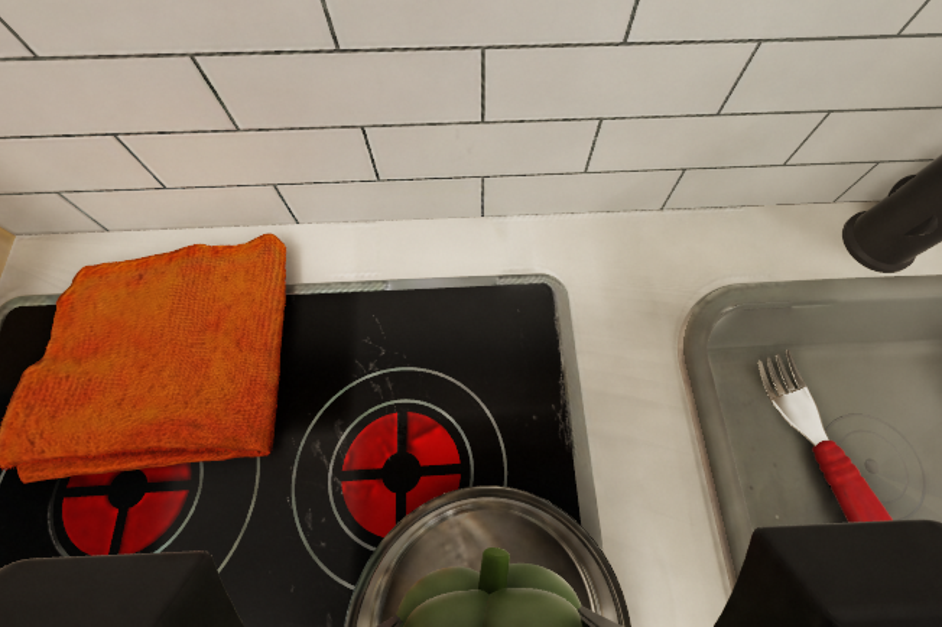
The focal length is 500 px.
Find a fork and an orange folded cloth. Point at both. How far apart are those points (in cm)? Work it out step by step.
Fork: at (861, 506), depth ~ 26.4 cm
Orange folded cloth: at (149, 383), depth ~ 22.0 cm
Difference across the image ~ 35.3 cm
Depth difference = 26.4 - 22.0 = 4.4 cm
Distance = sqrt(difference across the image**2 + depth difference**2) = sqrt(35.3**2 + 4.4**2) = 35.6 cm
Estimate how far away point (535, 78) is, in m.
0.19
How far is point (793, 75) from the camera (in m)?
0.19
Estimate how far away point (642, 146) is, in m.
0.23
